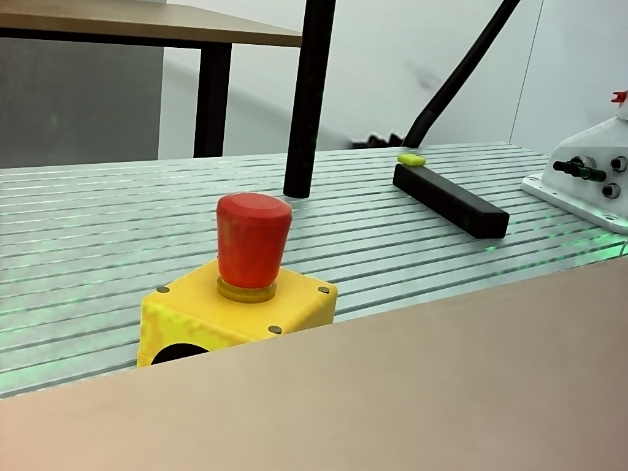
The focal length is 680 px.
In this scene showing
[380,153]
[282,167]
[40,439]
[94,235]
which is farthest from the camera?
[380,153]

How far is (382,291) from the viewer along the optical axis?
49.5cm

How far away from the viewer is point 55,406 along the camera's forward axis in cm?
12.6

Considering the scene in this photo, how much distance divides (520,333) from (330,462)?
0.079m

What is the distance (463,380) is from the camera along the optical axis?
0.505 ft

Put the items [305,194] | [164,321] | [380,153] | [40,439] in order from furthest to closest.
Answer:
1. [380,153]
2. [305,194]
3. [164,321]
4. [40,439]

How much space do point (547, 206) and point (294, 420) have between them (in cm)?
69.5

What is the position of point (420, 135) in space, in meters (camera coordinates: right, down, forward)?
(0.149, -0.141, 0.960)

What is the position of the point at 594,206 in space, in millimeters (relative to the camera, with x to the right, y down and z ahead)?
(310, -31, 755)

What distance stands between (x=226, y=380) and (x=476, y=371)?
5.8cm

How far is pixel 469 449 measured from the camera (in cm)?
13.1

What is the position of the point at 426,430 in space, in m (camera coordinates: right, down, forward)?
(0.022, 0.038, 0.134)

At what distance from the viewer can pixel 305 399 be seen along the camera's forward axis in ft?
0.455

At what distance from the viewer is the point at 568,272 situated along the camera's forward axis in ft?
0.749

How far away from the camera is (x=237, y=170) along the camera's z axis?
740 millimetres

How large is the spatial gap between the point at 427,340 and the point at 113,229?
414mm

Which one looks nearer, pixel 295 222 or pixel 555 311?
pixel 555 311

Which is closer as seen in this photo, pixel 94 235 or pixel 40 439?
pixel 40 439

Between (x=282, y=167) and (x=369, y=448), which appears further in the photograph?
(x=282, y=167)

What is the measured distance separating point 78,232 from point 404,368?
1.376ft

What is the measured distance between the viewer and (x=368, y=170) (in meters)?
0.815

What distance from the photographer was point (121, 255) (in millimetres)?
494

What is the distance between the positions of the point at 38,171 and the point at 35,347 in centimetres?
32.5
